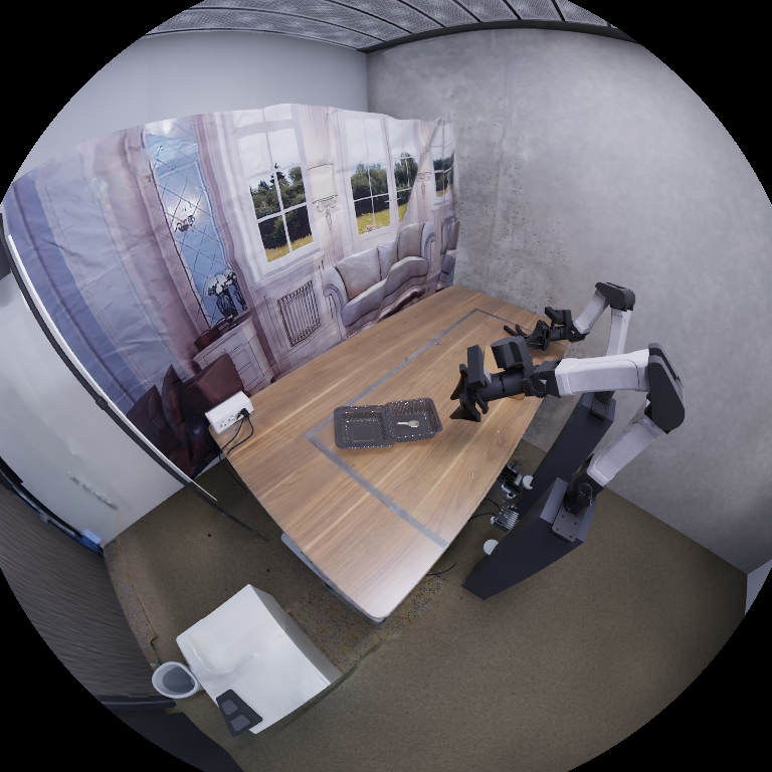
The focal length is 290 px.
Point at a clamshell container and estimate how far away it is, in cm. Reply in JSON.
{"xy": [360, 420], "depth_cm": 81.8}
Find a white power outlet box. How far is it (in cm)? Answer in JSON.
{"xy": [231, 409], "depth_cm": 78.1}
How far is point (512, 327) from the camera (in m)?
1.258
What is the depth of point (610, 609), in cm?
91.0
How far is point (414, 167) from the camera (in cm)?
91.8
